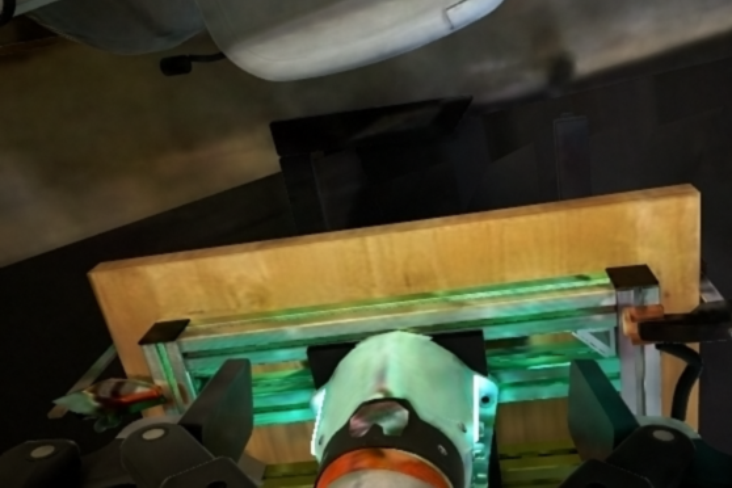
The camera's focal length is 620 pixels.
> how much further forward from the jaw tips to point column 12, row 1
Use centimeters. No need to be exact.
28 cm
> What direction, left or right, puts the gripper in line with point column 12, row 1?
left
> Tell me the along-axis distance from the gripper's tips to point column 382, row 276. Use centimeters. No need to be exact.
43 cm
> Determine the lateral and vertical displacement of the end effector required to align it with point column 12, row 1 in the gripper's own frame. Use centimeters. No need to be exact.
left: 28 cm, up: 14 cm
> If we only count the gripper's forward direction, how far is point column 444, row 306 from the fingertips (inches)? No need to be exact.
16 in
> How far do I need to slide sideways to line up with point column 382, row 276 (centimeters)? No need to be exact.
left: 4 cm
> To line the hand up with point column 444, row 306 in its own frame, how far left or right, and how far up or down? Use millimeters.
right: 26 mm, down: 115 mm
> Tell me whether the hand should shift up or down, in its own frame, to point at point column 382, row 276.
down
